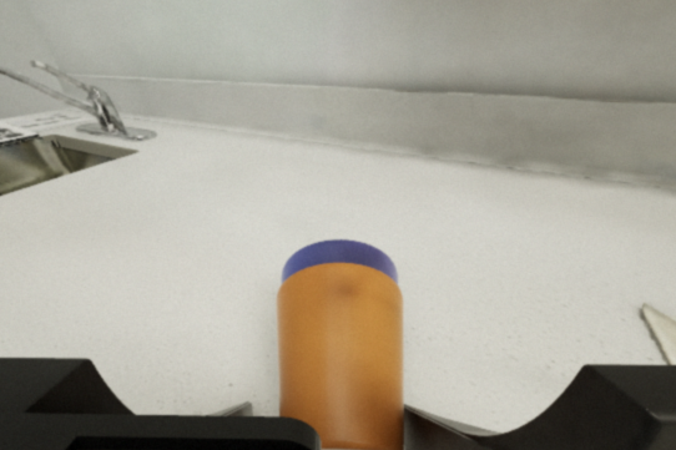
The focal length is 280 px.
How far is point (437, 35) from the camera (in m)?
0.438
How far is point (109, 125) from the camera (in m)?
0.652
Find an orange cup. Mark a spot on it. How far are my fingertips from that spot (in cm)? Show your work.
Where the fingertips would meet: pixel (325, 411), depth ≈ 14.4 cm
Orange cup: pixel (331, 338), depth ≈ 12.6 cm
Forward = object depth − fingertip depth = 12.6 − 14.4 = -1.8 cm
Right of the fingertips ≈ 0.2 cm
Down from the fingertips ≈ -4.2 cm
Distance = √(forward² + right² + down²) = √((-1.8)² + 0.2² + (-4.2)²) = 4.6 cm
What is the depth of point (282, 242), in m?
0.301
